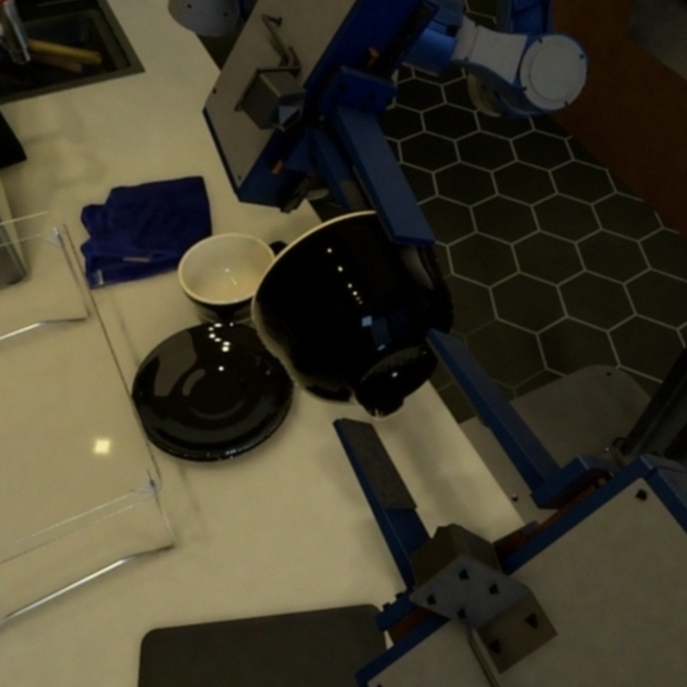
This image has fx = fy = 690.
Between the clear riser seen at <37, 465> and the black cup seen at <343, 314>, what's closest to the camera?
the black cup
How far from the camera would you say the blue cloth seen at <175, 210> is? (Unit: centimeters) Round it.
88 centimeters
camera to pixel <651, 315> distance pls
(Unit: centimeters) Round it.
195 centimeters
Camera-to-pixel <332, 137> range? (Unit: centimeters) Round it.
38 centimeters
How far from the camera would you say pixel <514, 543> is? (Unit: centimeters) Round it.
27 centimeters
